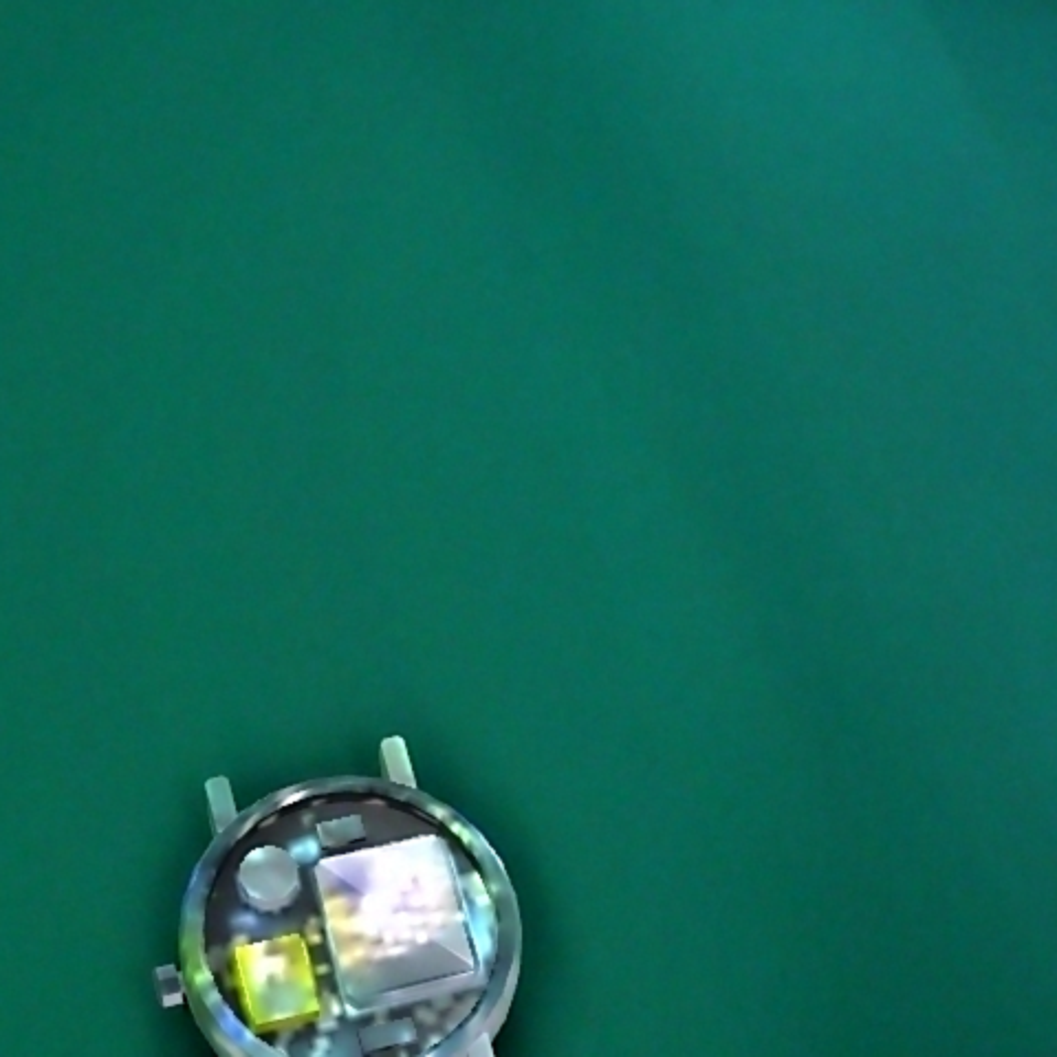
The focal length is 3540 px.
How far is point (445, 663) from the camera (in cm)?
40.8
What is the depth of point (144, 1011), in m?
0.388
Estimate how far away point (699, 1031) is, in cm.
38.8
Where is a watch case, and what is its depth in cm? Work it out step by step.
Pixel: (426, 914)
Edges: (184, 896), (514, 896)
Apparent size = 514 - 184 = 330 px
Real size: about 3.6 cm
Depth = focal length * real size / apparent size = 3540 * 3.6 / 330 = 38.6 cm
